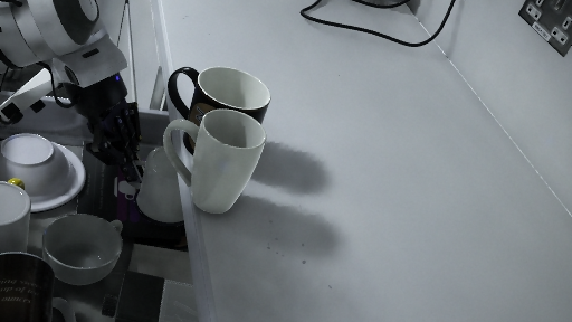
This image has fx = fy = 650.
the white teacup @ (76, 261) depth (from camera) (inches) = 33.9
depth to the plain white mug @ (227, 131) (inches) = 28.6
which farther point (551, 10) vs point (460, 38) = point (460, 38)
